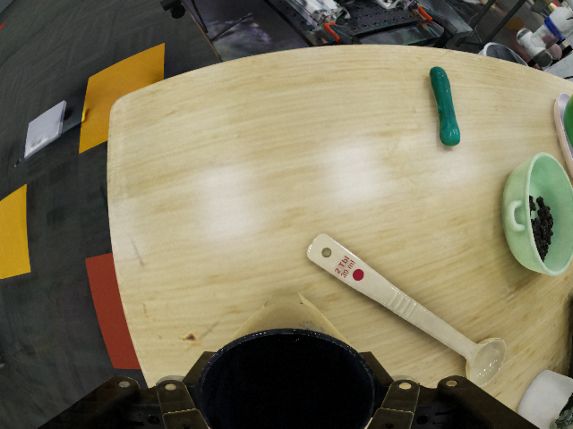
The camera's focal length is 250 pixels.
Q: How far would I have to move to get from the light green bowl at (x=536, y=171) to the beige spoon at (x=381, y=291) in a straight line? Answer in a sentence.
A: Between the light green bowl at (x=536, y=171) and the beige spoon at (x=381, y=291), the distance is 0.298 m.
Q: does the light green bowl at (x=536, y=171) exceed 0.15 m in distance from the camera
Yes or no?
A: Yes.
Q: Find the depth of the spot at (x=261, y=402). Tell me briefly.
A: The depth of the spot at (x=261, y=402) is 0.120 m.
Q: I'm checking: the beige spoon at (x=381, y=291) further than 0.12 m from the camera? Yes or no?
A: Yes.
Q: Quick one: depth of the teal green rod at (x=445, y=96)? Answer in a sentence.
A: The teal green rod at (x=445, y=96) has a depth from the camera of 0.228 m.
Q: Estimate the camera's range to the spot at (x=408, y=374). Answer in a sentence.
A: Seen from the camera, the spot at (x=408, y=374) lies at a depth of 0.212 m.
